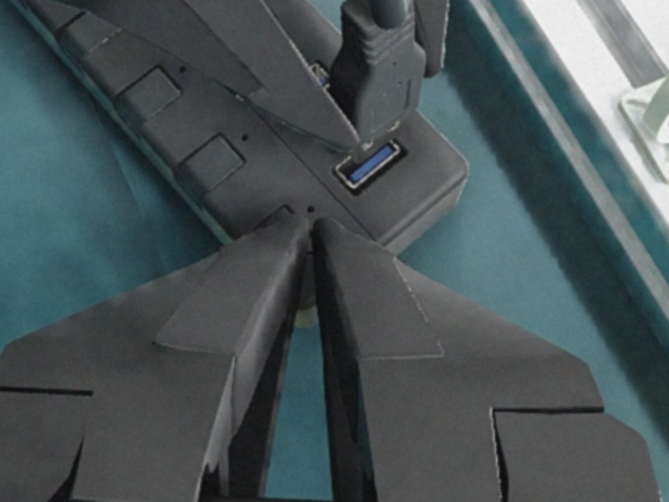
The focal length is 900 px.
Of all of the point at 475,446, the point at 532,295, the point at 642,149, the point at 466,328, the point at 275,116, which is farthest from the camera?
the point at 532,295

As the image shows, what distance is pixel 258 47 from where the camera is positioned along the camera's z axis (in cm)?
13.5

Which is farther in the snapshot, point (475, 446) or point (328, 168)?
point (328, 168)

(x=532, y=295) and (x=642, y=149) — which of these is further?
(x=532, y=295)

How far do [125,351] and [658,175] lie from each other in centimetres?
11.8

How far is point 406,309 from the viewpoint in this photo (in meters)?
0.112

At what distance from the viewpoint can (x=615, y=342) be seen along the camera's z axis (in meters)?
0.196

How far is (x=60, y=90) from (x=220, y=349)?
13.6cm

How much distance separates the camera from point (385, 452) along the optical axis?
0.085m

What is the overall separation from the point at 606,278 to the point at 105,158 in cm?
11.7

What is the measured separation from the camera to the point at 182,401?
90 mm

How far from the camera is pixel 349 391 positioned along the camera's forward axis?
0.335 ft

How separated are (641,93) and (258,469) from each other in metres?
0.106

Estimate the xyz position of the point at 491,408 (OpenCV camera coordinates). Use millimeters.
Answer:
(16, 16, 91)

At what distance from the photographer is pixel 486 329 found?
4.18 inches

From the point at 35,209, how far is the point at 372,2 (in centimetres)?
10.9

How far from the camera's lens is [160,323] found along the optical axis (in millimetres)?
104

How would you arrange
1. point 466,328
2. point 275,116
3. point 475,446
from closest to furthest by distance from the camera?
point 475,446, point 466,328, point 275,116

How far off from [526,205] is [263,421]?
95 mm

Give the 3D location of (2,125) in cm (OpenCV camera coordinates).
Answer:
(-7.8, -3.0, 21.0)

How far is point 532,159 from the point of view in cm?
20.8

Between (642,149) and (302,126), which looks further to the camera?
(642,149)

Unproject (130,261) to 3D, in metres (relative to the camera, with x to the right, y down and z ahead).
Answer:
(-0.046, 0.002, 0.200)
